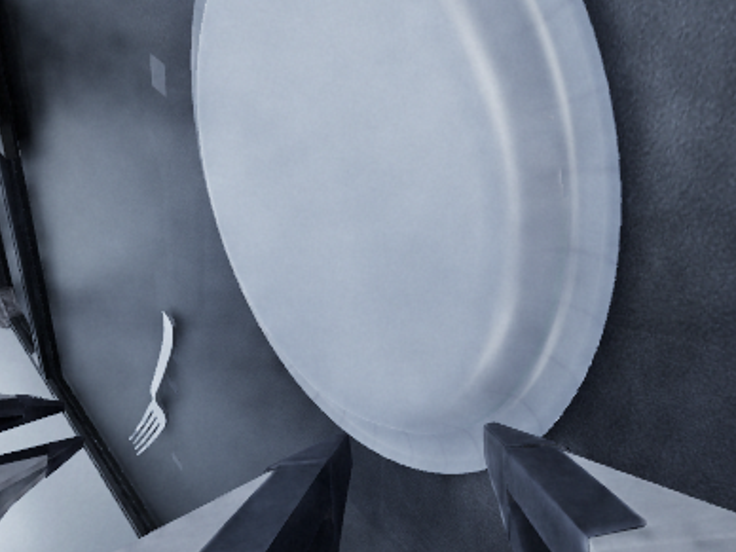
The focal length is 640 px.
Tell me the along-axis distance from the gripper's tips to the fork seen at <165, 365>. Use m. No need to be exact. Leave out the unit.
0.33
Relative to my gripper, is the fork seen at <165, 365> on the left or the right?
left
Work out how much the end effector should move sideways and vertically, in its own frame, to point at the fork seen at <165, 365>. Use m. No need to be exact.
0.19 left, 0.14 down
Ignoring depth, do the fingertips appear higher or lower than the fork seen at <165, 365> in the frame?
lower
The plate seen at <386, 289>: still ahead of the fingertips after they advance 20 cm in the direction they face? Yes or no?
no
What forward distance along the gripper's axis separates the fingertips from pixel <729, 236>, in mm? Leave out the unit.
14
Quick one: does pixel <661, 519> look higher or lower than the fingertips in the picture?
lower
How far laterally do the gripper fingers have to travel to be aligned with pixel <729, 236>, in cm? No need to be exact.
8 right
